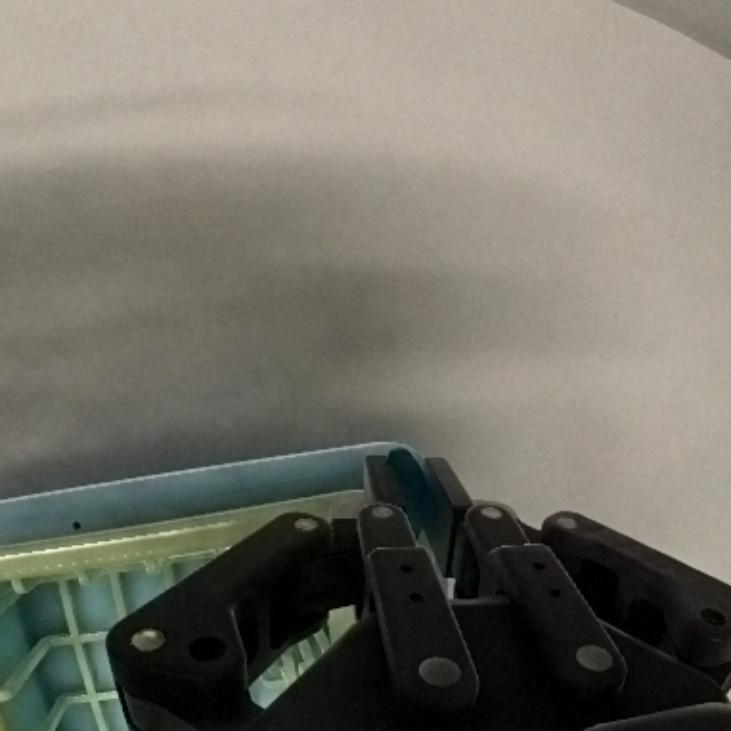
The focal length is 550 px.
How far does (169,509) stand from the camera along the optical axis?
0.573 ft

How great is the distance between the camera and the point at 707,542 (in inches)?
14.87

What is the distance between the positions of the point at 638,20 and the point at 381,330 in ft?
1.444

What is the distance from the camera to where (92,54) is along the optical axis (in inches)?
11.12

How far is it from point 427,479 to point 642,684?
0.098 meters

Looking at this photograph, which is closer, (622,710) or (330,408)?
(622,710)

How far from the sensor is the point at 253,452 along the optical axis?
283 mm

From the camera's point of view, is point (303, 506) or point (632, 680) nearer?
point (632, 680)

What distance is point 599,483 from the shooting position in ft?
1.138

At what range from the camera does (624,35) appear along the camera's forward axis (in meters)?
0.422

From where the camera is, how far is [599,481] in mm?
347

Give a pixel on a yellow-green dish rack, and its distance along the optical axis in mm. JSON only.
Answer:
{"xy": [115, 548], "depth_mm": 160}

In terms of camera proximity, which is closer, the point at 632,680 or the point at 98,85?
the point at 632,680

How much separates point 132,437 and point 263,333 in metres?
0.088

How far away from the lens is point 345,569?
116mm

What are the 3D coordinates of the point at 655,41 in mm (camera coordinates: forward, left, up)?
(437, -286, 333)

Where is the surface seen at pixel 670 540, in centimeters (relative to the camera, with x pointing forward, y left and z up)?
(36.4, -23.7, -12.5)

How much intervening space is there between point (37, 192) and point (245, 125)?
0.126 meters
